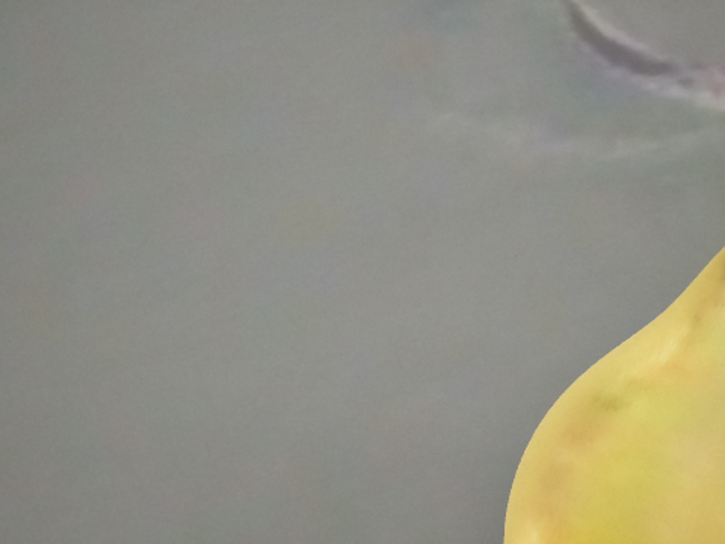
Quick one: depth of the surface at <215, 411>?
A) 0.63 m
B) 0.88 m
A)

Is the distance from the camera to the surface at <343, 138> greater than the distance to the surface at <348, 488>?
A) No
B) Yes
B)

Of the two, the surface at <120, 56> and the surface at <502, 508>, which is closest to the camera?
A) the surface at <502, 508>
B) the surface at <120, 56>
A)

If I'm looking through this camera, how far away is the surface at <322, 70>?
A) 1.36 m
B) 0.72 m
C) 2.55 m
B)

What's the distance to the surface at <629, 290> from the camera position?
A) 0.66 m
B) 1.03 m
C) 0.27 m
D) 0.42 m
A)

